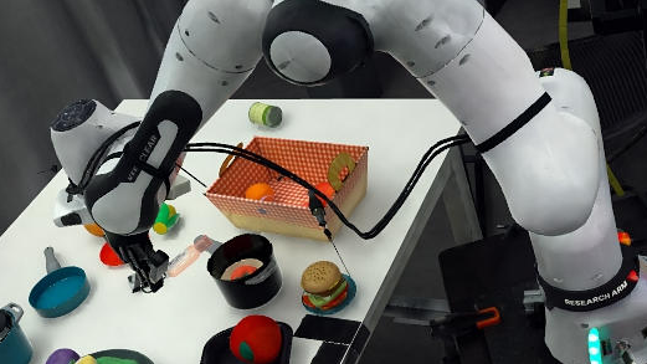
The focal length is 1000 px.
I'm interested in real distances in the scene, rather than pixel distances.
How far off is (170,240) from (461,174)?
23.26 inches

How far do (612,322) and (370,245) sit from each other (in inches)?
21.62

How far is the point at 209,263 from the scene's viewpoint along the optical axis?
1.71 meters

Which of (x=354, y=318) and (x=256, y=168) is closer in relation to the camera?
(x=354, y=318)

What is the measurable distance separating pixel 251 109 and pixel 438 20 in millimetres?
1111

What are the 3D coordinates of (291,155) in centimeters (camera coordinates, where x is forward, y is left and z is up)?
(192.0, 6.2, 5.0)

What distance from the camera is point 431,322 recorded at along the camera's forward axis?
1509mm

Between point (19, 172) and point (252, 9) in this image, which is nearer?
point (252, 9)

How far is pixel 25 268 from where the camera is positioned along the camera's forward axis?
201.7 centimetres

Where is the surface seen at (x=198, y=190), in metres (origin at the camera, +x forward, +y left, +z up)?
(2.050, 0.256, -0.018)

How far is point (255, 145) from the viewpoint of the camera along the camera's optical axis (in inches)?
76.72

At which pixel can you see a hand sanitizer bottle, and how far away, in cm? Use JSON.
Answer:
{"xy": [184, 260], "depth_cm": 161.6}

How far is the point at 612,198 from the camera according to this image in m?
2.79

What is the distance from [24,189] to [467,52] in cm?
210.2

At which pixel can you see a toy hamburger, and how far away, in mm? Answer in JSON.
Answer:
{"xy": [330, 283], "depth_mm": 1620}

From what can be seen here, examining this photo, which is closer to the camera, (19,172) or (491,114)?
(491,114)

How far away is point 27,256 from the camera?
2.05 metres

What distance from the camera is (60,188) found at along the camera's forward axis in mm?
2222

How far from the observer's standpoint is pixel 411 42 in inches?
42.94

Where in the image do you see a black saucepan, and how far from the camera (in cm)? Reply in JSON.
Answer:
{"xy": [252, 288], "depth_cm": 167.4}
